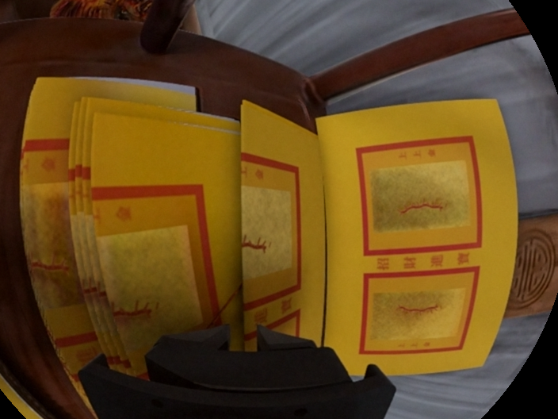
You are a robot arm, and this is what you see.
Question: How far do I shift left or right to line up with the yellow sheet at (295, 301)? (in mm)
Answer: Right 46 millimeters

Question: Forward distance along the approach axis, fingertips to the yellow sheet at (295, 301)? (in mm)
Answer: Roughly 51 millimeters

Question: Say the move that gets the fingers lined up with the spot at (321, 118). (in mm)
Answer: Right 89 millimeters, up 200 millimeters

